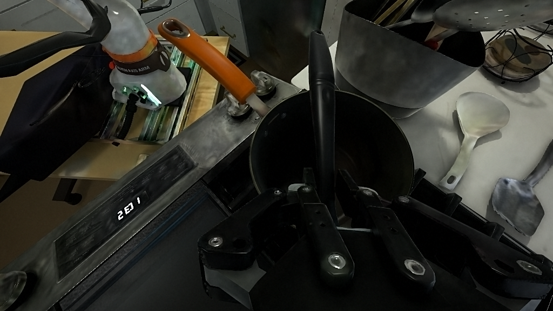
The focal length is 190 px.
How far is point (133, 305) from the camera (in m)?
0.255
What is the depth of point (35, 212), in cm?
124.0
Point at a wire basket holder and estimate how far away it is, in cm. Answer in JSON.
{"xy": [551, 59], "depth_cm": 34.4}
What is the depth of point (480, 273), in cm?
7.4
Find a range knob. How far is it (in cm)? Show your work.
Position in the image: (266, 85)
Edge pixels: (261, 72), (266, 94)
Size in the image = sqrt((266 - 261)^2 + (94 - 72)^2) = 23 px
True size: about 4.4 cm
Depth = focal length * true size / size in the image = 190 * 4.4 / 23 = 36.3 cm
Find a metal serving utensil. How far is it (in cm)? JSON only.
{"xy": [523, 200], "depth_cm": 31.7}
